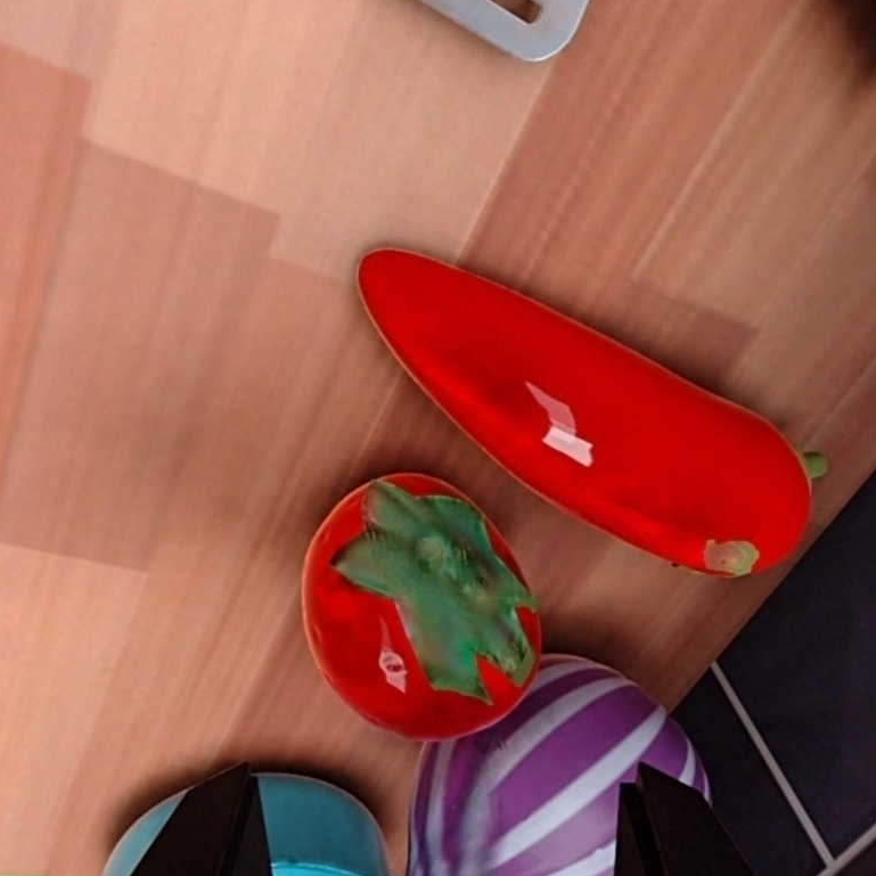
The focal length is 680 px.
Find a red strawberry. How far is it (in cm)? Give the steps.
Pixel: (408, 556)
Endpoints: (346, 497), (486, 726)
Span in the image = √((486 - 346)² + (726 - 497)²) = 268 px
Actual span ≈ 4.2 cm
Depth = focal length × actual span / span in the image = 680 × 4.2 / 268 = 10.7 cm
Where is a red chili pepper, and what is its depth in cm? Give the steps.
Pixel: (664, 439)
Endpoints: (368, 313), (801, 535)
Span in the image = √((801 - 368)² + (535 - 313)²) = 487 px
Actual span ≈ 8.0 cm
Depth = focal length × actual span / span in the image = 680 × 8.0 / 487 = 11.2 cm
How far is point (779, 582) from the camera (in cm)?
16.6
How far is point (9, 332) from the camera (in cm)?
10.8
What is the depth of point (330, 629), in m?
0.101
